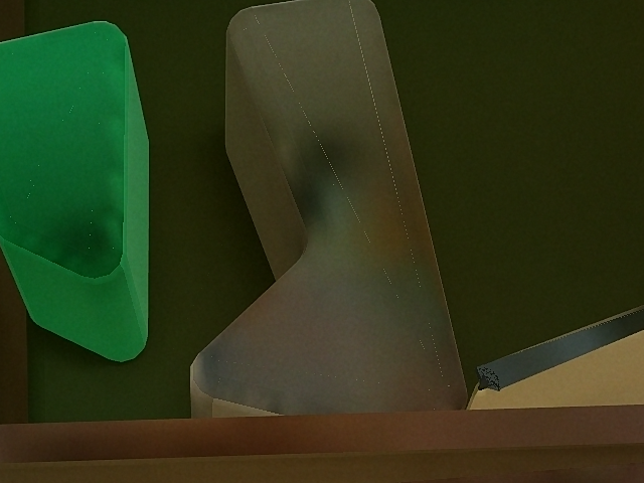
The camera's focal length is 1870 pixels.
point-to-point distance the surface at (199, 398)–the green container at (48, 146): 5 centimetres
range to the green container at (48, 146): 32 centimetres
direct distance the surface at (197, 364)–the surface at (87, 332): 5 centimetres
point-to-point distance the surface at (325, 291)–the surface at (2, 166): 6 centimetres
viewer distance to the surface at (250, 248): 36 centimetres
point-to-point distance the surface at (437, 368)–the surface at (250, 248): 7 centimetres
